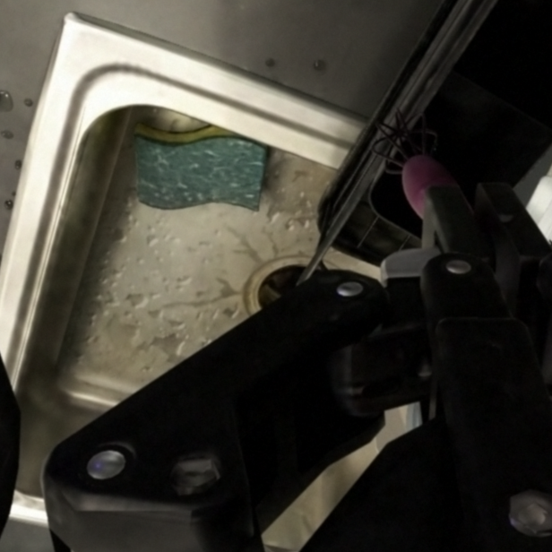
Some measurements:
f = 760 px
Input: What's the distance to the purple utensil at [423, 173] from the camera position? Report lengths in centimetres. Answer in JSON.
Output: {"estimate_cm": 20.1}
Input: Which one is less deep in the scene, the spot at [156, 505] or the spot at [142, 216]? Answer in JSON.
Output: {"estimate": "spot at [156, 505]"}
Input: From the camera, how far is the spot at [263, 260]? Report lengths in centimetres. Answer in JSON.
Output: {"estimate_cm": 75.8}
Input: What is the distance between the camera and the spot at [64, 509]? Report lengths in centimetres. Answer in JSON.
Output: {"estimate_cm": 8.3}
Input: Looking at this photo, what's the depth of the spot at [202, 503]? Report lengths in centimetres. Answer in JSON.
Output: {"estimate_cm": 8.0}
